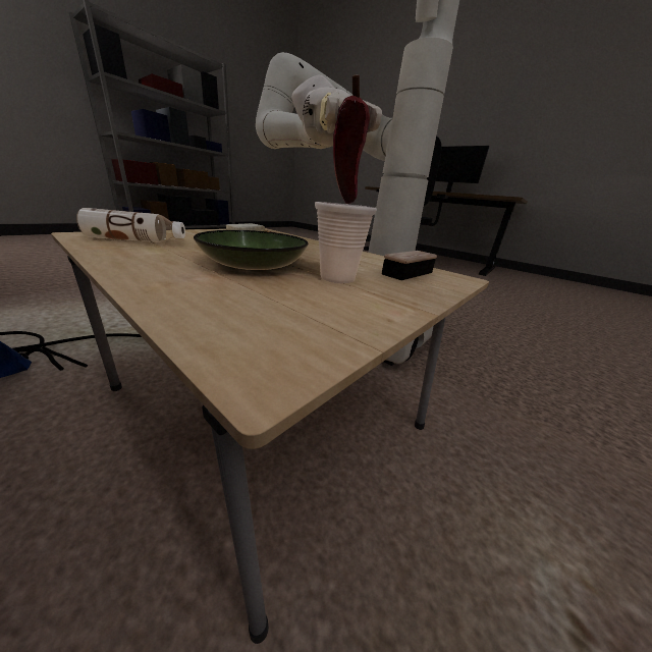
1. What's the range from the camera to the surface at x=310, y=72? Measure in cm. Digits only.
78.6
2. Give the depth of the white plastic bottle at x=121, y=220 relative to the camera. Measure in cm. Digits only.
58.2
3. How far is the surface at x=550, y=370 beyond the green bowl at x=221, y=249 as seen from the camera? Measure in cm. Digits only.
72.8
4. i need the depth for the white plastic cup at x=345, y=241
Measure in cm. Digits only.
42.2
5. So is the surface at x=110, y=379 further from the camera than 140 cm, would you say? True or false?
false
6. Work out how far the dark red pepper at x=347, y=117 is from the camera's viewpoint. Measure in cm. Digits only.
35.9
